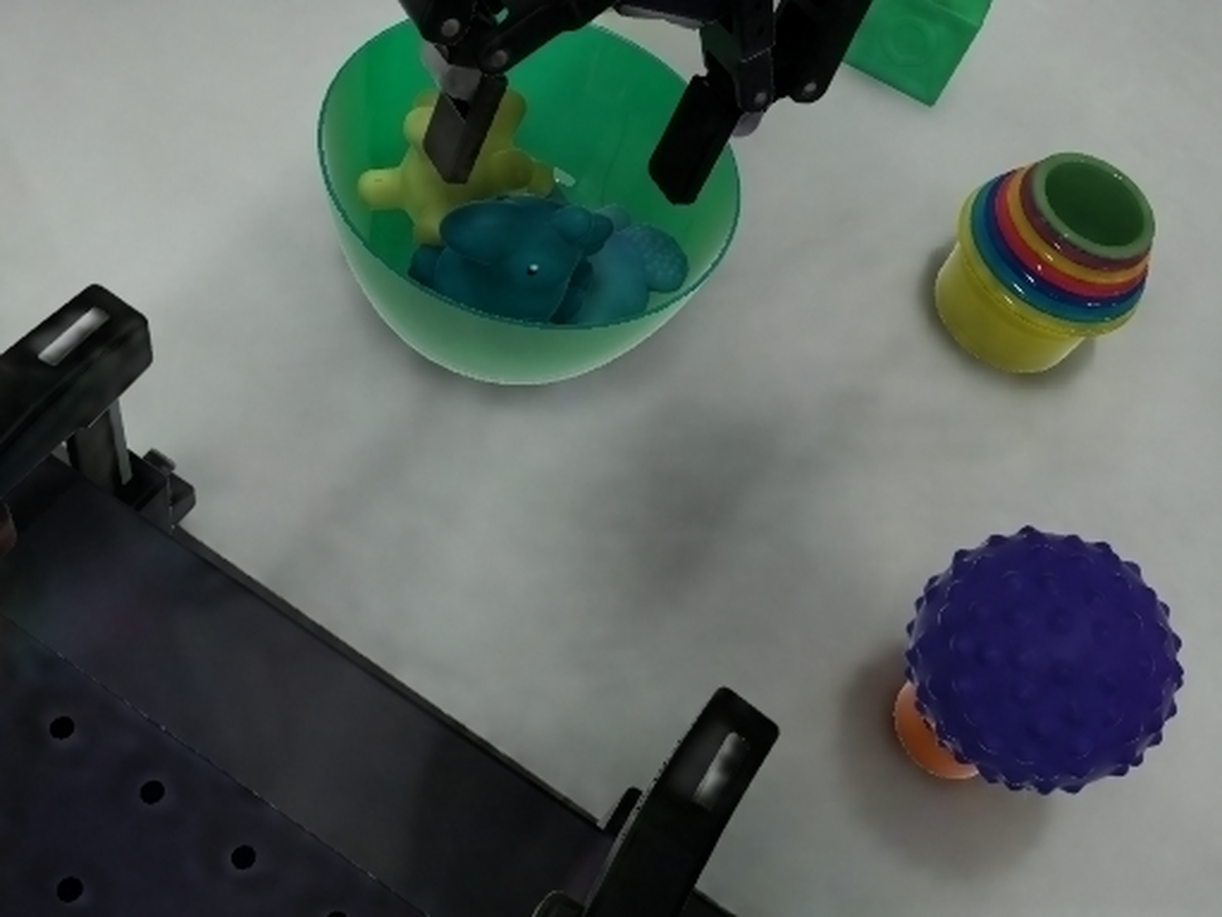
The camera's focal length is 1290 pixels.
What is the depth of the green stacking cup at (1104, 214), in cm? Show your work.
True size: about 5.5 cm
Opposite edges: (1035, 168), (1150, 244)
Apparent size = sqrt((1150 - 1035)^2 + (244 - 168)^2) = 138 px
Distance = focal length * true size / apparent size = 1290 * 5.5 / 138 = 51.4 cm
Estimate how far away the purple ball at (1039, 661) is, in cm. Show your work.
True size: about 8.2 cm
Opposite edges: (916, 709), (1169, 613)
Apparent size = sqrt((1169 - 916)^2 + (709 - 613)^2) = 271 px
Distance = focal length * true size / apparent size = 1290 * 8.2 / 271 = 39.0 cm
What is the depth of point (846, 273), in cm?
58.0
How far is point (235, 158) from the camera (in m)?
0.532
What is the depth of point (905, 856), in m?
0.450
